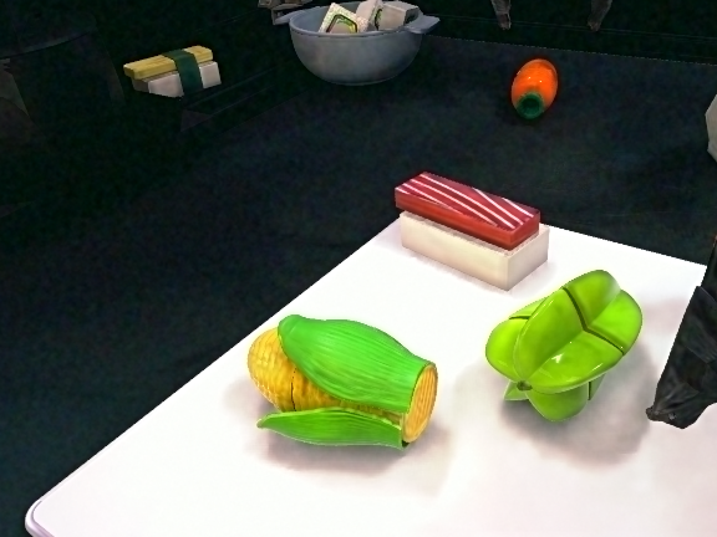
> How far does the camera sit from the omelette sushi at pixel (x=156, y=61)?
approx. 0.630 metres
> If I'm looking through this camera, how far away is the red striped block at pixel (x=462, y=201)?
approx. 0.346 metres
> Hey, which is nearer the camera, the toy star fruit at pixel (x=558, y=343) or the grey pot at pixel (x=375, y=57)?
the toy star fruit
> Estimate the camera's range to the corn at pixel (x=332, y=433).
approx. 0.240 metres
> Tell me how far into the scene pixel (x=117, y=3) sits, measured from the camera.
approx. 0.696 metres
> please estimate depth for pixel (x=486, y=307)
approx. 0.323 metres
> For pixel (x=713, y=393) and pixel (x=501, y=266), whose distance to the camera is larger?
pixel (x=501, y=266)
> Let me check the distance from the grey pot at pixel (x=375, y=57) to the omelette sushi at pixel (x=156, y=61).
approx. 0.203 metres
